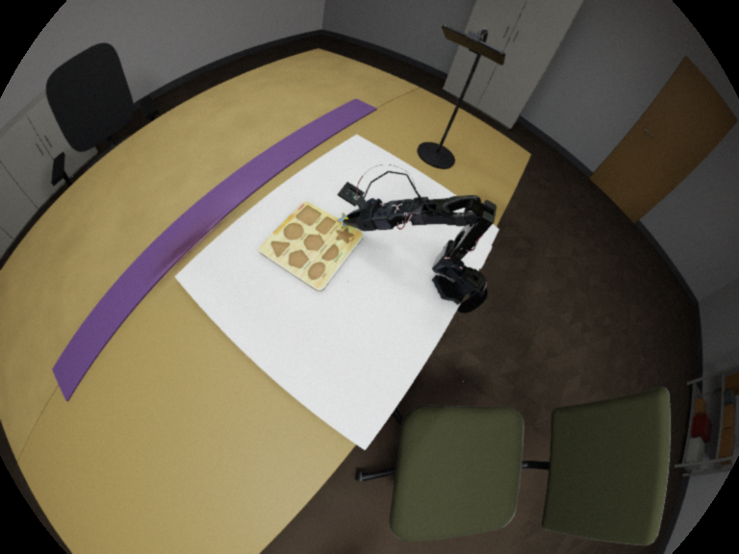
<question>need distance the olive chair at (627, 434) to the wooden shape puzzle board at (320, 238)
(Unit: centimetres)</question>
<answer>95.8</answer>
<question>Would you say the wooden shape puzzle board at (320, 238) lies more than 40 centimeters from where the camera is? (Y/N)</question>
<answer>Y</answer>
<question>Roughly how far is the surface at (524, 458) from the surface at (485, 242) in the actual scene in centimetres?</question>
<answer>127.4</answer>
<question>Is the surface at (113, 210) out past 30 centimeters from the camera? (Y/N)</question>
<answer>Y</answer>
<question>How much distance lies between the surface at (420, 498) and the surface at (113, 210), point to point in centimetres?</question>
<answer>129.4</answer>
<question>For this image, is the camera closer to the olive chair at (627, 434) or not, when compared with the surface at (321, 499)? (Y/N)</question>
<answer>Y</answer>
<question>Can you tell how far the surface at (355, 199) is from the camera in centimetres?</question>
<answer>57.0</answer>
